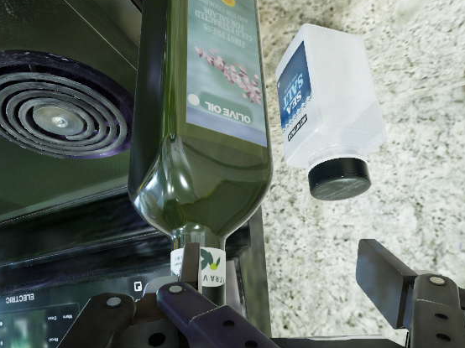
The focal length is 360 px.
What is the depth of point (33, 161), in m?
0.493
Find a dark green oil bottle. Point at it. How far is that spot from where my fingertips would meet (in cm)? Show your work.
Where the fingertips would meet: at (277, 254), depth ~ 16.7 cm
Dark green oil bottle: at (202, 135), depth ~ 18.7 cm
Forward = object depth - fingertip depth = 18.7 - 16.7 = 2.0 cm
Right of the fingertips ~ -3.6 cm
Down from the fingertips ~ -6.0 cm
Straight-line distance = sqrt(forward**2 + right**2 + down**2) = sqrt(2.0**2 + (-3.6)**2 + (-6.0)**2) = 7.3 cm
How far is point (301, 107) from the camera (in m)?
0.339
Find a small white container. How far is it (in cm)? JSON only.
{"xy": [313, 122], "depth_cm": 31.7}
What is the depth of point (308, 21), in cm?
35.7
